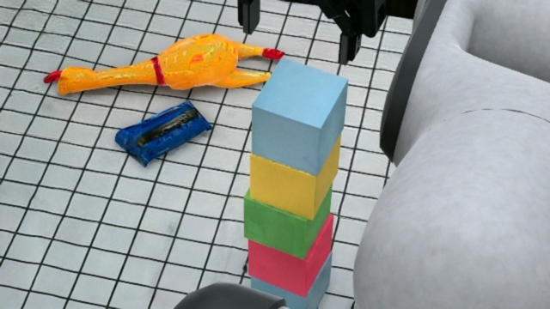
What distance is the green cube at column 270, row 229 from the camera at? Round it. Spell it out.

One hundred fifteen centimetres

How far does the camera sit from the light blue cube at column 303, row 99? Round it. Spell it out.

One hundred three centimetres

Which one is farther, camera-wise: point column 209, row 51 or the yellow cube at column 268, row 190?

Point column 209, row 51

So is point column 80, row 299 further from the camera than 70 centimetres, would you say? Yes or no?

Yes

what is distance of the pink cube at column 283, row 265 to the camera
Round it. Spell it out.

One hundred eighteen centimetres

